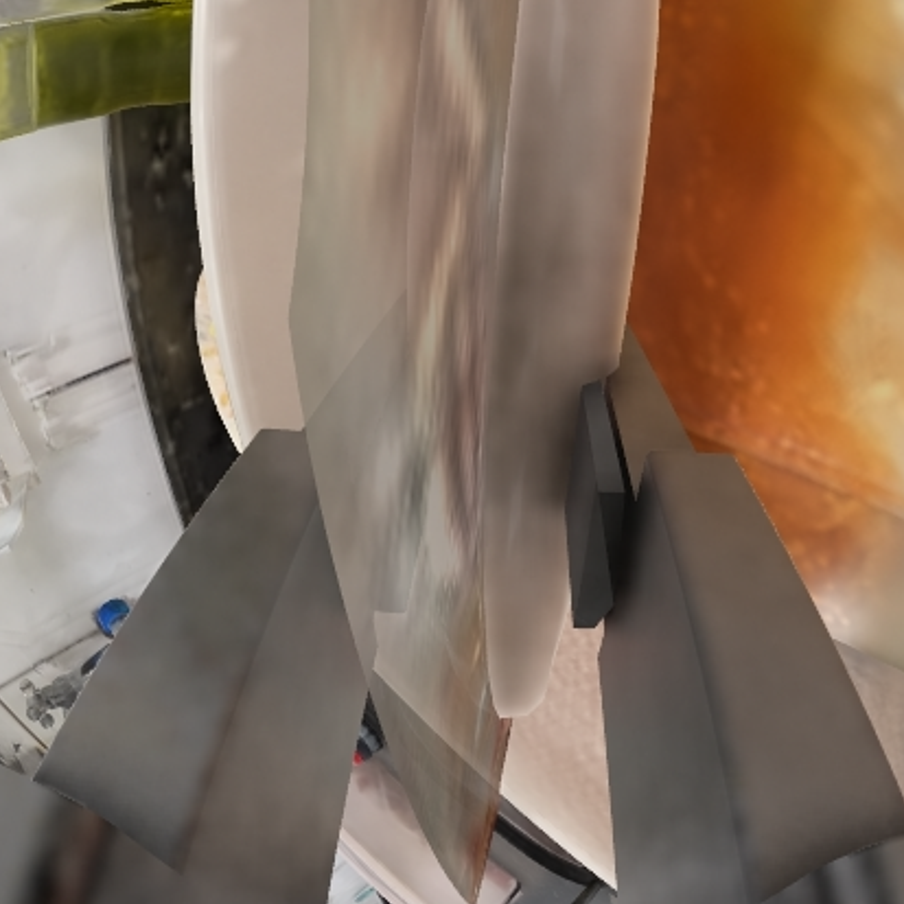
With the gripper as reference, the yellow detergent bottle at (x=125, y=60) sits to the left.
The approach depth from the fingertips to the yellow detergent bottle at (x=125, y=60) is about 200 mm.
